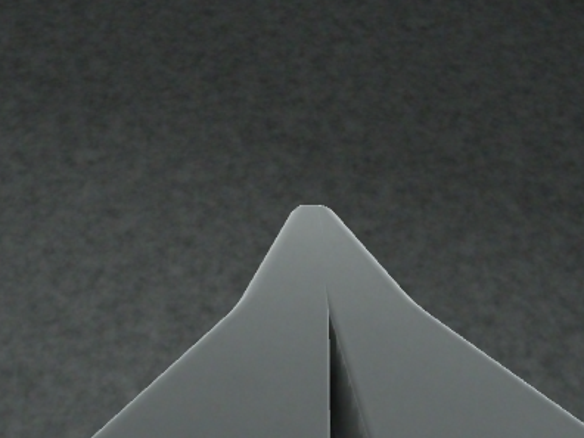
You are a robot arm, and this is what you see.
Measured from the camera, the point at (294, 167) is 0.624 meters away.
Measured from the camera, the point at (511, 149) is 0.640 meters away.
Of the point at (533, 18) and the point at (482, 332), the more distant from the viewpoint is the point at (533, 18).
